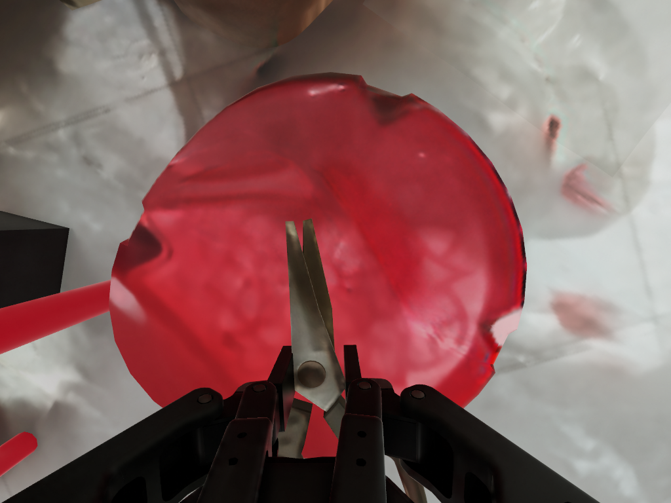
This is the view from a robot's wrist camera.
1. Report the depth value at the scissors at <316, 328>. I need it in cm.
14.1 centimeters
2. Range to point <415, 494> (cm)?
14.6 centimeters
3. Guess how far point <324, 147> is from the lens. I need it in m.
0.236 meters
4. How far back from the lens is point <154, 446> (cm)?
8.4 centimeters
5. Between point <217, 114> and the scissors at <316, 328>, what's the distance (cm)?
19.2 centimeters
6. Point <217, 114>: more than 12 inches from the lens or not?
no
